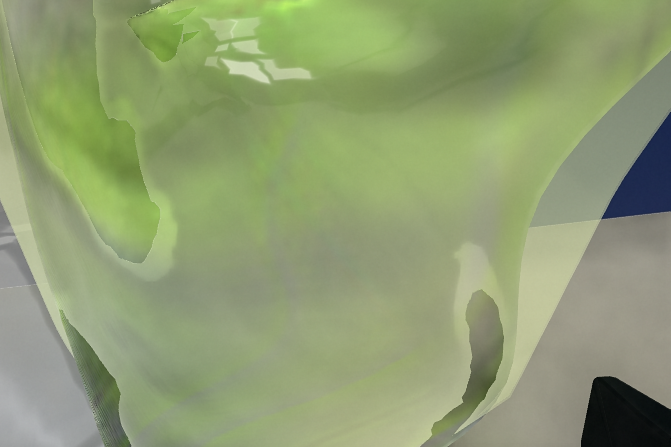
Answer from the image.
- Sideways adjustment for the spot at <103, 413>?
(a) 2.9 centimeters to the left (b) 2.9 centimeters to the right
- (a)
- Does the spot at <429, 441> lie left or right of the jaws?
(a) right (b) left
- (a)
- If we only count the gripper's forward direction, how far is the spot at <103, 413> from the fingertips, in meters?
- 0.005 meters.
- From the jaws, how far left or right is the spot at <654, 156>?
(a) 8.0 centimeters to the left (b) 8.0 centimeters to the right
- (b)
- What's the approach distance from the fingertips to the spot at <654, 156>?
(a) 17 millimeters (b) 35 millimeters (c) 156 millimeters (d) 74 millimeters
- (d)
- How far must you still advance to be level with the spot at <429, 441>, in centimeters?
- 0.5 centimeters.
